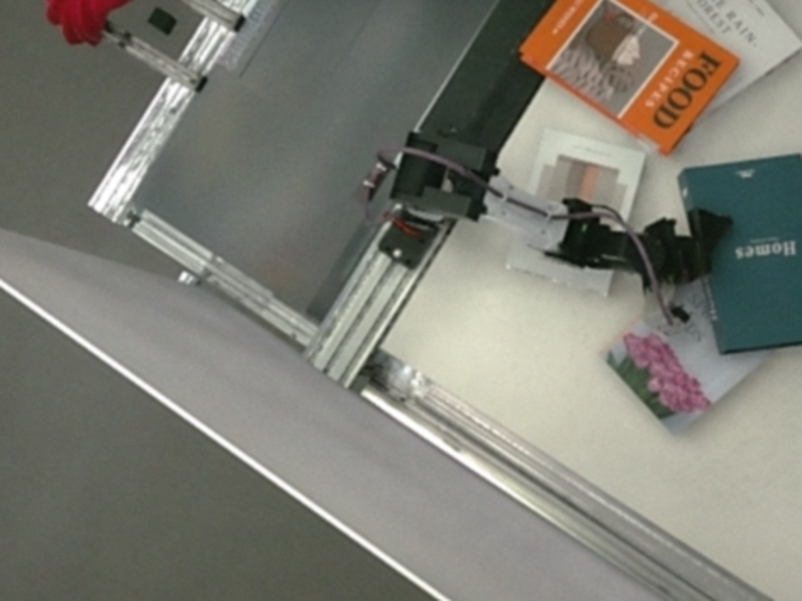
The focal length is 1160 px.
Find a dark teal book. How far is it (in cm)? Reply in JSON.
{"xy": [748, 286], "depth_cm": 165.2}
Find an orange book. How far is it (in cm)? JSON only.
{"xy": [651, 67], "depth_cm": 173.8}
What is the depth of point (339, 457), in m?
1.184
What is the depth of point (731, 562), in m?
1.674
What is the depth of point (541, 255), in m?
1.767
